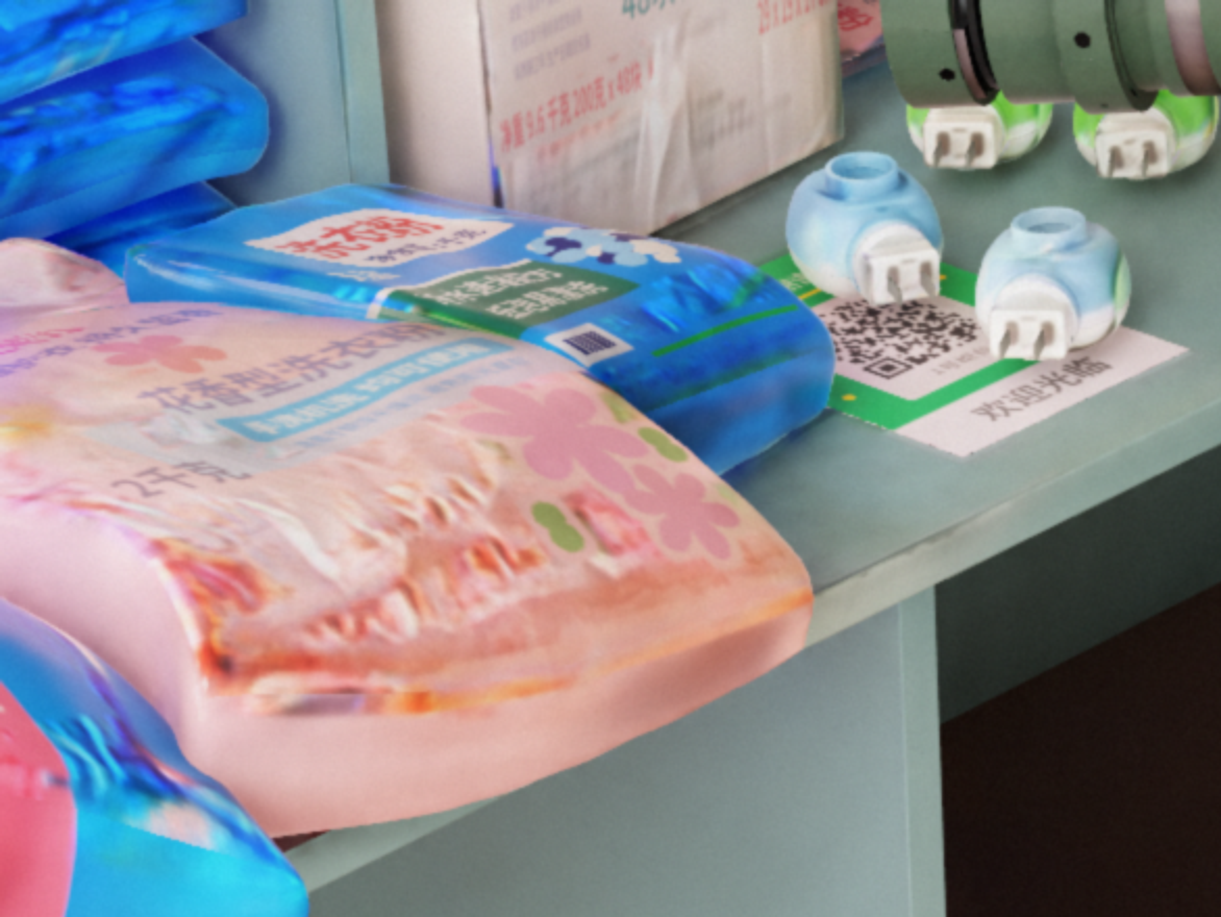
Is the blue plug at pixel (1067, 284) small enough across to fit a 0.4ft opening? (Y/N)
Answer:
Y
Taking depth into account, what's the distance between the blue plug at pixel (1067, 284) and the small blue detergent bag at pixel (726, 378) in feet? Reply in plain English.
Answer:
Between the blue plug at pixel (1067, 284) and the small blue detergent bag at pixel (726, 378), the distance is 0.5ft.
